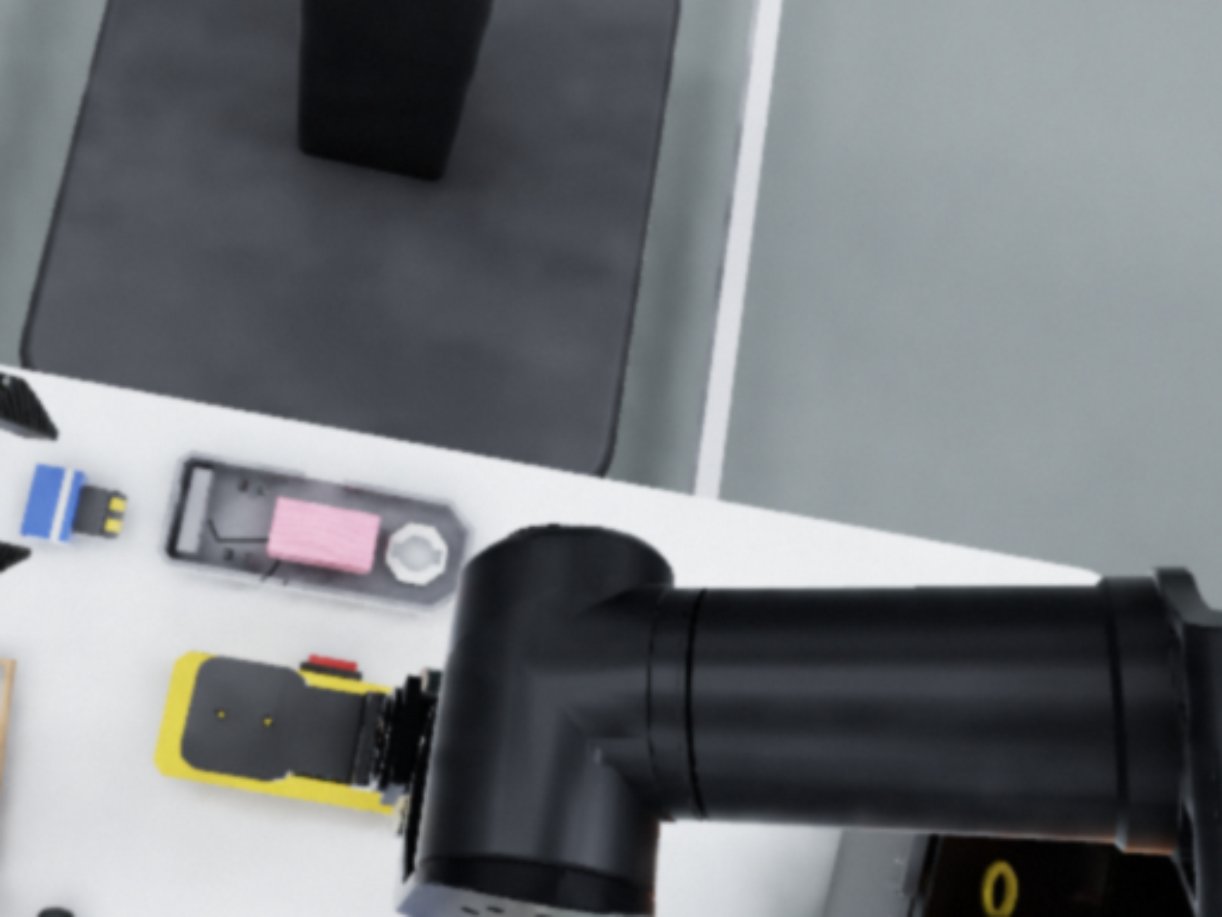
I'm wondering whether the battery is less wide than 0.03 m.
no
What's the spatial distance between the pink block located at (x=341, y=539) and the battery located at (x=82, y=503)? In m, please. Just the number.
0.161
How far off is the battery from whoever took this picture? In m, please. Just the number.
0.851
